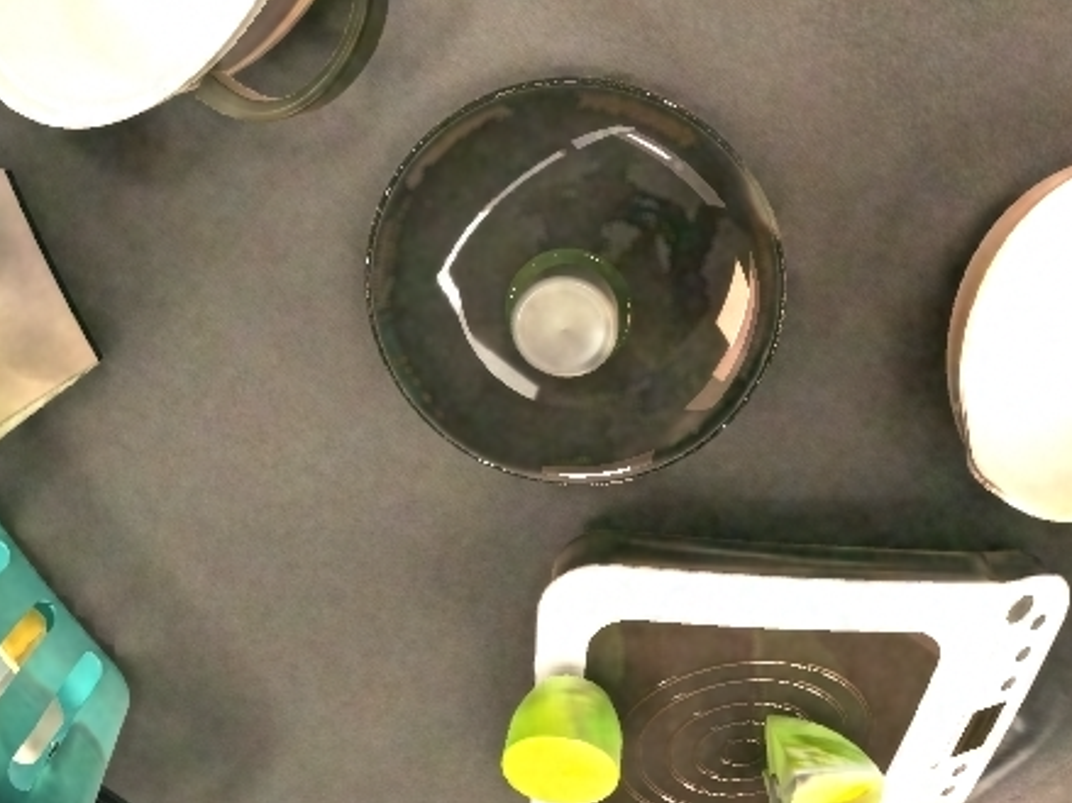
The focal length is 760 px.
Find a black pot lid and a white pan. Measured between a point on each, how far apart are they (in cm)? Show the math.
Black pot lid: pixel (597, 306), depth ≈ 17.6 cm
White pan: pixel (1063, 355), depth ≈ 21.4 cm
Difference across the image ≈ 14.2 cm
Depth difference = 21.4 - 17.6 = 3.8 cm
Distance = √(difference across the image² + depth difference²) = √(14.2² + 3.8²) = 14.7 cm
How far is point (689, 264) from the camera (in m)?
0.187
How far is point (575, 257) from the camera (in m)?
0.185
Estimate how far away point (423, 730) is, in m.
0.273
